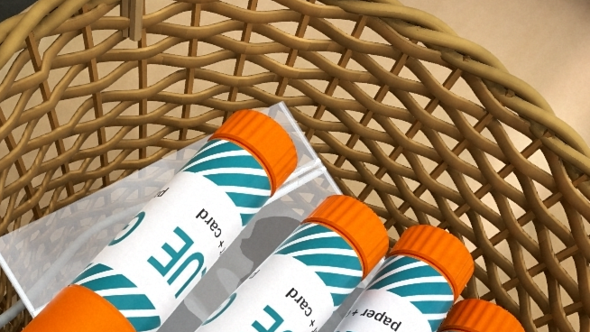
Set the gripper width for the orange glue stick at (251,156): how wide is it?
1.8 centimetres
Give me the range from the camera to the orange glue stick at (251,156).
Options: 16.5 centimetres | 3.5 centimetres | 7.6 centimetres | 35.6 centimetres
16.5 centimetres
